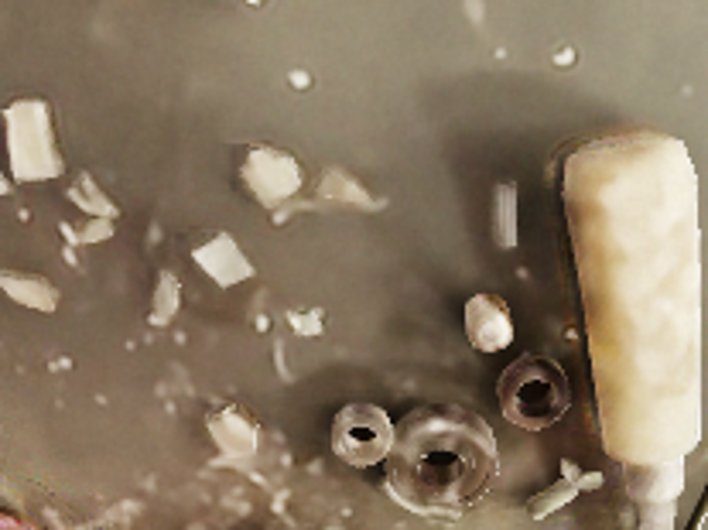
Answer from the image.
Report the depth value at the spot at pixel column 682, row 364. 7.0 in
How far off is the bearing at column 415, row 435 from whoever took this picture? 8.1 in
What's the z-distance of the spot at pixel column 620, row 203 from the camera? 6.4 in
Find the distance between the spot at pixel column 535, row 408 and the camera. 8.2 in
Quick one: depth of the spot at pixel column 644, row 487? 7.7 in
Along the viewing direction, how far away is the spot at pixel column 295, row 319? 8.1 in
What distance separates the spot at pixel column 668, row 459 from the camera? 7.3 in
I want to know how far the spot at pixel column 631, row 384 is from the camera. 7.1 in
